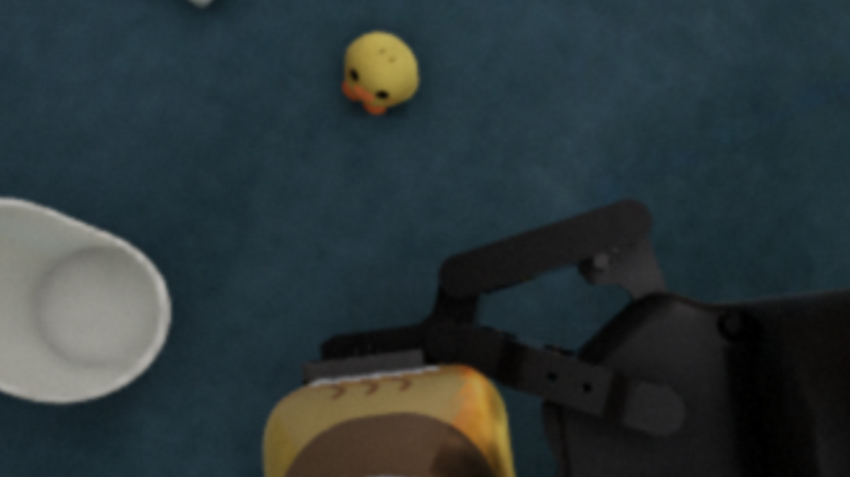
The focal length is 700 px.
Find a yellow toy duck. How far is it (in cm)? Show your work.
Location: (379, 73)
Opposite edges: (379, 33), (379, 114)
Apparent size = 114 - 33 = 81 px
Physical size ≈ 3.7 cm
Distance = focal length × physical size / apparent size = 700 × 3.7 / 81 = 32.0 cm
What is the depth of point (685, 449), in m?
0.179
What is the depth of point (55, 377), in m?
0.248
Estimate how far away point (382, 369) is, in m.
0.197
